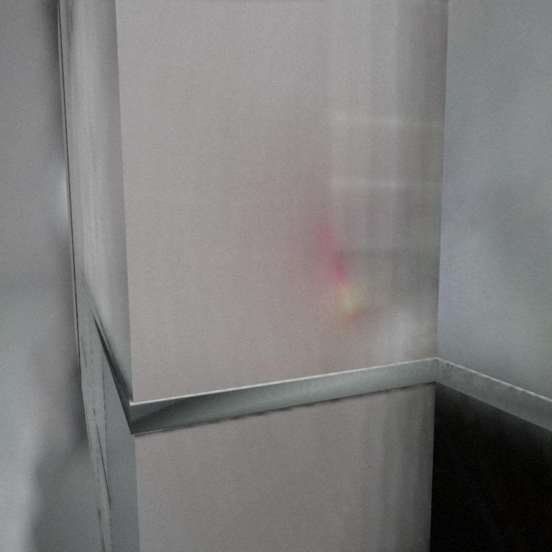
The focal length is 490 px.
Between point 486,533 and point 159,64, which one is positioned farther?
point 486,533

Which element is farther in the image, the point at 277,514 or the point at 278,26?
the point at 277,514

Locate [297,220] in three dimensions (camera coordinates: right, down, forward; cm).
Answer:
(2.5, -6.5, 57.5)

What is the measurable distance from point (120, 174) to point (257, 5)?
233 millimetres

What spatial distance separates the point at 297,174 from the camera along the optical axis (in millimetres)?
569

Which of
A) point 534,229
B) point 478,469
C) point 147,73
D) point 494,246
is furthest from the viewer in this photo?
point 478,469

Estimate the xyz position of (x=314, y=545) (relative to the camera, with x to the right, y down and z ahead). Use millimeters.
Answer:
(50, 347, 637)

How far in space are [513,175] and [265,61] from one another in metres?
0.303

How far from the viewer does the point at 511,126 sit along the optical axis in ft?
1.809

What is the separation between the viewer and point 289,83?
55.3cm

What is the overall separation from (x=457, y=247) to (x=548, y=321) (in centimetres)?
15.0

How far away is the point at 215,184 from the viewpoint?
532 millimetres

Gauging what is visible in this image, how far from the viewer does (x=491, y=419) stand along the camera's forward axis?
601mm

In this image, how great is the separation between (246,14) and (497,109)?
30.1 cm

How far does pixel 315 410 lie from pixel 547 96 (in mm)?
434

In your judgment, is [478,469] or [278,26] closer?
[278,26]

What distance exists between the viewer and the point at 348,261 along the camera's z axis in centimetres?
60.9

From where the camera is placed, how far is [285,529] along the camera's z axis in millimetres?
616

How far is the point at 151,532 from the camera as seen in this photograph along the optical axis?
21.53 inches

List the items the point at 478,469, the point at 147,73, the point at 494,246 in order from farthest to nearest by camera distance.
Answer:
the point at 478,469
the point at 494,246
the point at 147,73

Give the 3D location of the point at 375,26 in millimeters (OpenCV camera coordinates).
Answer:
(118, -297, 588)

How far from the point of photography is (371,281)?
62.6 cm

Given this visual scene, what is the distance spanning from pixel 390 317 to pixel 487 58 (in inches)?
13.01
